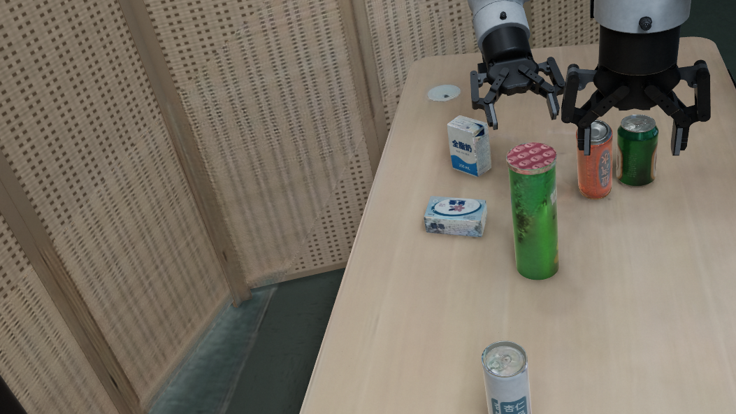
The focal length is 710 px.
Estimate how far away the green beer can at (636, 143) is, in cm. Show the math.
Physical span ≈ 12.5 cm
Edges: (635, 187), (638, 114)
Apparent span = √((638 - 635)² + (187 - 114)²) = 73 px
Depth = focal length × physical span / apparent span = 710 × 12.5 / 73 = 121.6 cm
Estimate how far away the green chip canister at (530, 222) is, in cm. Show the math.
Physical span ≈ 6.5 cm
Edges: (513, 224), (557, 221)
Apparent span = √((557 - 513)² + (224 - 221)²) = 44 px
Depth = focal length × physical span / apparent span = 710 × 6.5 / 44 = 104.9 cm
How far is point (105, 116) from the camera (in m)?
1.707
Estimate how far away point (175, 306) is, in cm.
200.4
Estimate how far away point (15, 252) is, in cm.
151.5
